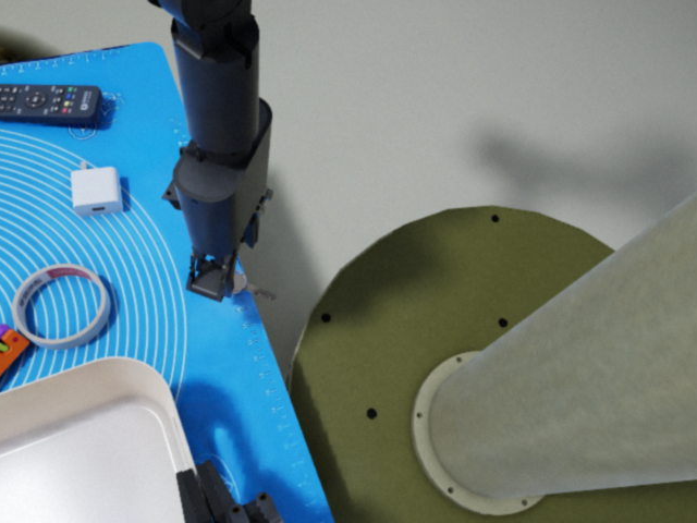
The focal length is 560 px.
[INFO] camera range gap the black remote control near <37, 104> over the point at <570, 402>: 29cm.
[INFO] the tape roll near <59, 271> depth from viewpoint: 59cm.
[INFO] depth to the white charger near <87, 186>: 62cm.
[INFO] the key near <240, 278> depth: 62cm.
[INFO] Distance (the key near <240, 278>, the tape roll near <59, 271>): 18cm.
